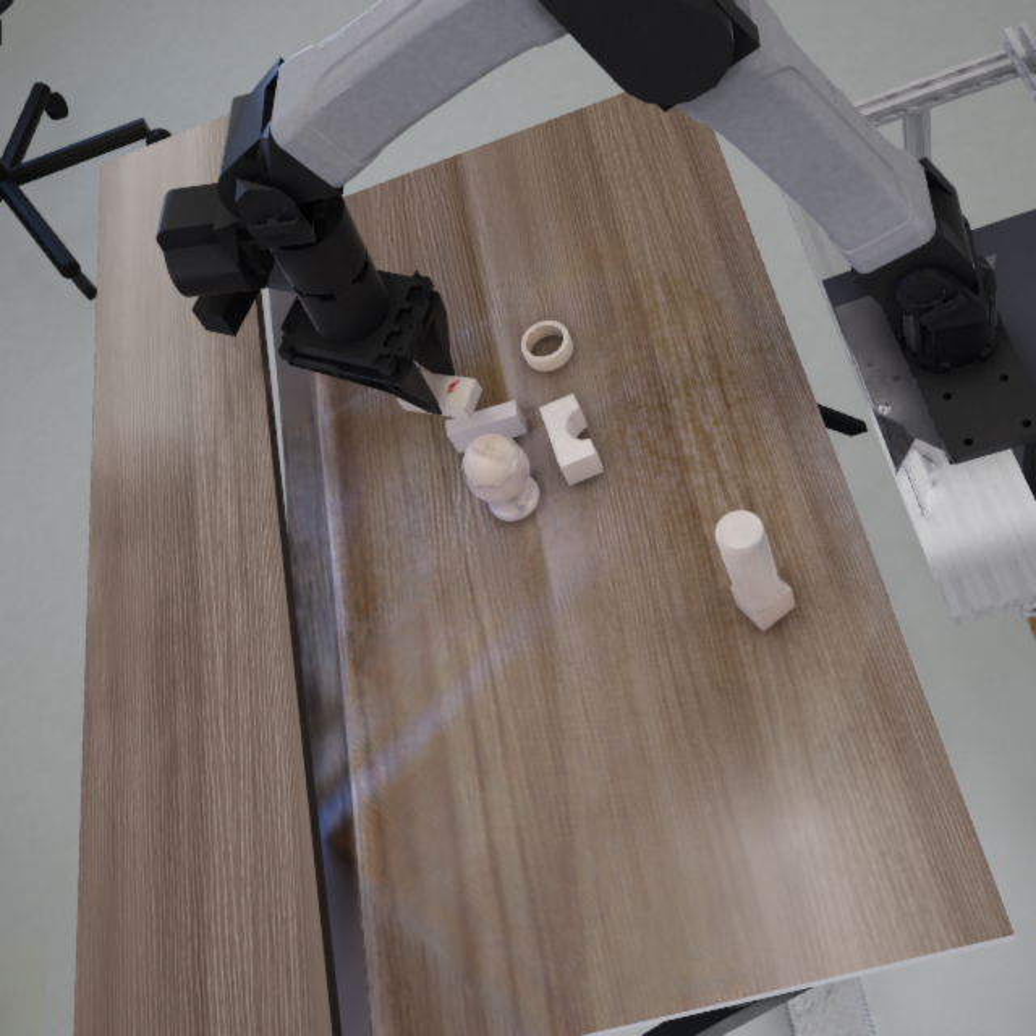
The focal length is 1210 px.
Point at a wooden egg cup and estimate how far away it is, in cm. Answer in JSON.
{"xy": [517, 496], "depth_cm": 94.7}
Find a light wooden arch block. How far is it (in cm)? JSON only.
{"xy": [570, 424], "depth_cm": 95.5}
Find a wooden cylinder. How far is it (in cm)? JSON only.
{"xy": [755, 562], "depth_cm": 76.1}
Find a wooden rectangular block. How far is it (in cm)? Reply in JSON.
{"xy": [462, 394], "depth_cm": 92.4}
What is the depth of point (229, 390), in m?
0.929
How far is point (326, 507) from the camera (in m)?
1.019
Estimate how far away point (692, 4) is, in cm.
58.7
